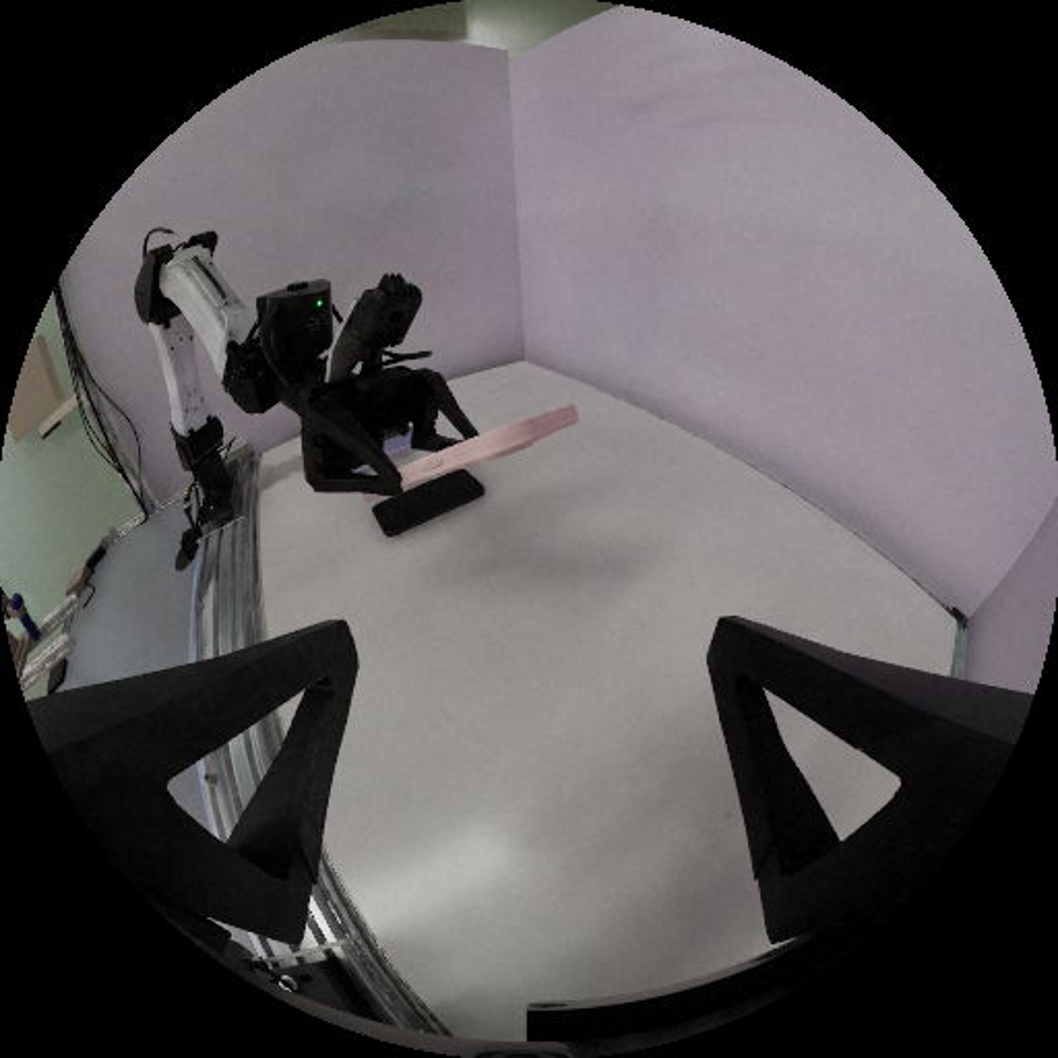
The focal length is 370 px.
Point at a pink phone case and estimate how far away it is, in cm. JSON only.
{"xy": [561, 418], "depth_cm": 18.4}
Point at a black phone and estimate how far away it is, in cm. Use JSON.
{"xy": [428, 501], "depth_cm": 46.8}
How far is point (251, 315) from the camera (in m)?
0.260
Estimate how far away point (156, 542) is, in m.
0.454
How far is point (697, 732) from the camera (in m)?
0.244
